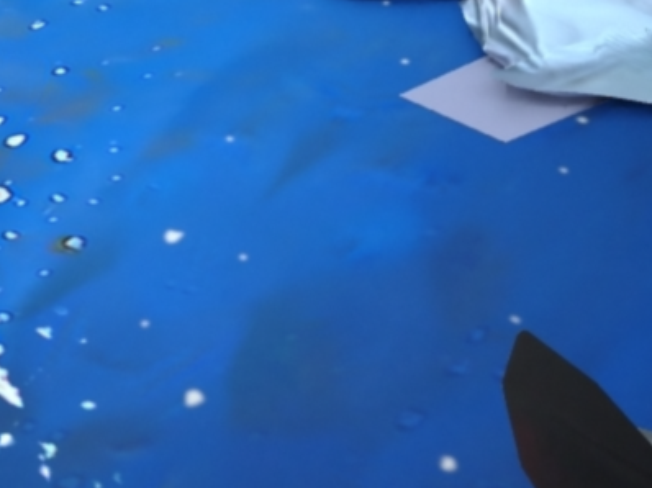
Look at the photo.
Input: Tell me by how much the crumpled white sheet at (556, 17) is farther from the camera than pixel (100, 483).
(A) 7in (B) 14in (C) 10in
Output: A
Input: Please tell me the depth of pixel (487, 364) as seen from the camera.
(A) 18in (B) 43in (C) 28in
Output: A
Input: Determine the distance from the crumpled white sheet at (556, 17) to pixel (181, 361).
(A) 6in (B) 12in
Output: B
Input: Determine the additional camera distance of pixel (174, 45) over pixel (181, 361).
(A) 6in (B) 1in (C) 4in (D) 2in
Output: A
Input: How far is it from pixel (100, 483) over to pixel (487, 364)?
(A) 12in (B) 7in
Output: B
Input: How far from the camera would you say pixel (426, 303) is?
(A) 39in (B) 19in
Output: B
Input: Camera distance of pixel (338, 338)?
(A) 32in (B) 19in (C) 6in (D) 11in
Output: B
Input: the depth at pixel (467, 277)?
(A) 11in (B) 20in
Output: B
